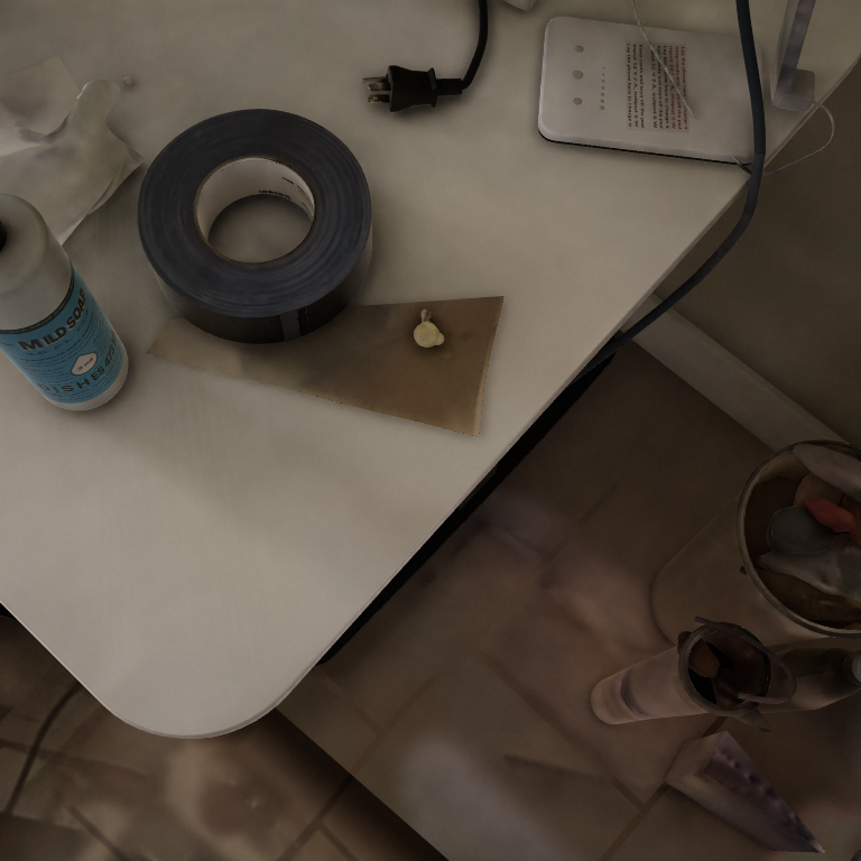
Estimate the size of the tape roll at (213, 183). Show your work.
Actual size ≈ 16.0 cm
Edges: (254, 109), (254, 344)
Size in pixels = 344 − 109 = 235 px
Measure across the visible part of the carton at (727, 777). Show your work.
Actual size ≈ 19.1 cm
Edges: (682, 747), (812, 834)
Size in pixels = √((812 − 682)² + (834 − 747)²) = 156 px
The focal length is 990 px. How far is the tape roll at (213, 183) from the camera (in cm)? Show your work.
Distance = focal length × actual size / size in pixels = 990 × 16.0 / 235 = 67.4 cm
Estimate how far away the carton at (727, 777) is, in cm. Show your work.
Distance = focal length × actual size / size in pixels = 990 × 19.1 / 156 = 121.2 cm
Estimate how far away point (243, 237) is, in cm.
70.8
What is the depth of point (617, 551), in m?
1.41
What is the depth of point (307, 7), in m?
0.77
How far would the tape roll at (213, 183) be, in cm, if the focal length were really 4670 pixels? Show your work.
Distance = focal length × actual size / size in pixels = 4670 × 16.0 / 235 = 318.0 cm
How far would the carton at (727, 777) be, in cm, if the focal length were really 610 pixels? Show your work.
Distance = focal length × actual size / size in pixels = 610 × 19.1 / 156 = 74.7 cm
